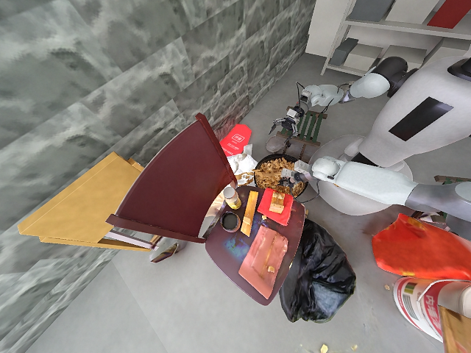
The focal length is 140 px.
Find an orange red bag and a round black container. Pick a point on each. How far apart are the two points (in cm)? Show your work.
Orange red bag: pixel (431, 257), depth ≈ 76.2 cm
Round black container: pixel (262, 164), depth ≈ 97.0 cm
Offset in the image plane ≈ 101.7 cm
Depth offset = 97.0 - 76.2 = 20.8 cm
Total distance = √(offset in the image plane² + depth offset²) = √(101.7² + 20.8²) = 103.8 cm
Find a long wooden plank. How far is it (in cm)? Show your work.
Location: (246, 231)
Opposite edges: (244, 233), (254, 191)
Size in pixels = √((254 - 244)² + (233 - 191)²) = 43 px
Actual size ≈ 22.6 cm
Distance from the camera = focal length × actual size / size in pixels = 140 × 22.6 / 43 = 73.6 cm
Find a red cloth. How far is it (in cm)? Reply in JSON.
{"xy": [285, 216], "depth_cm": 71.2}
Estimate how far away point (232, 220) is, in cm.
70.3
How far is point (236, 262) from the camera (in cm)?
65.9
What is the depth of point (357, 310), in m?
0.842
